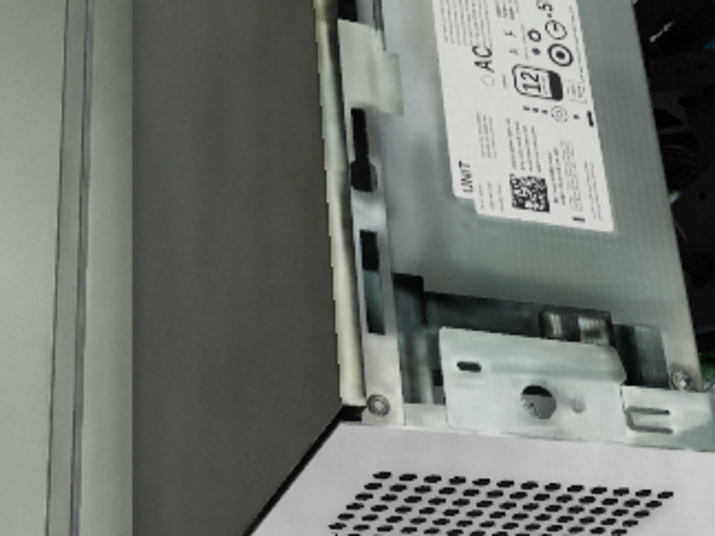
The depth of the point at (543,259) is 0.41 meters.
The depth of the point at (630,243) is 0.42 meters.
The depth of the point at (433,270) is 0.40 meters.
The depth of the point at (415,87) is 0.42 meters.
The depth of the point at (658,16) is 0.54 meters.
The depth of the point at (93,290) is 0.55 meters.
